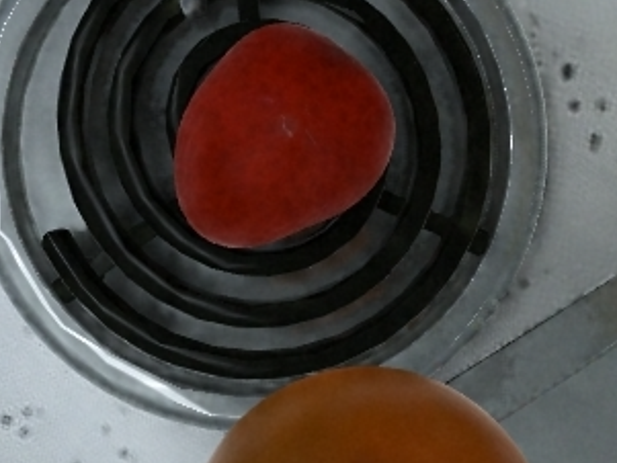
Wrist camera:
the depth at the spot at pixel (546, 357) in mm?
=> 226
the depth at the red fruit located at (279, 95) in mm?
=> 165
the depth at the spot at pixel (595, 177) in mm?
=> 223
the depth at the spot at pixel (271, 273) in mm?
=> 207
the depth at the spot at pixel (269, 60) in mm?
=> 170
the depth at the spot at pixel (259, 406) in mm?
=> 105
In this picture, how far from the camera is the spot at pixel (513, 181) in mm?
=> 211
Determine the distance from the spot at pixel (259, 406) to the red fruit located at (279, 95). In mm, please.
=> 74
